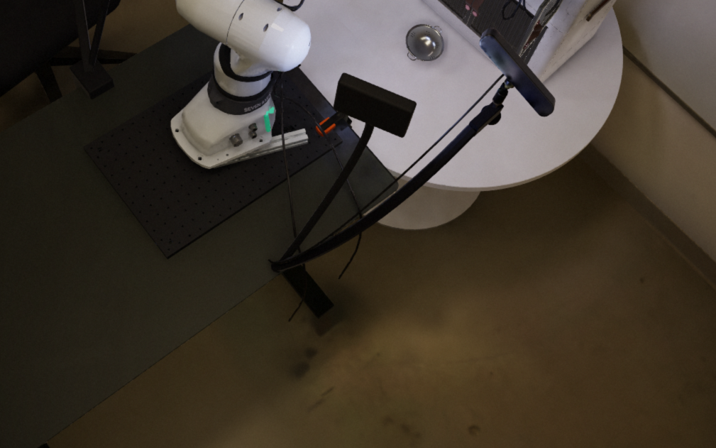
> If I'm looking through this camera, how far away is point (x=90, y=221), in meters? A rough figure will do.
Point (x=90, y=221) is at a depth of 1.8 metres.
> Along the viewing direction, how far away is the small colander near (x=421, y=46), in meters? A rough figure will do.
The z-distance from the camera to the small colander near (x=421, y=46) is 2.2 metres.
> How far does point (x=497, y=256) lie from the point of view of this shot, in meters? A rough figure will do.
From the lens, point (x=497, y=256) is about 2.8 metres away.
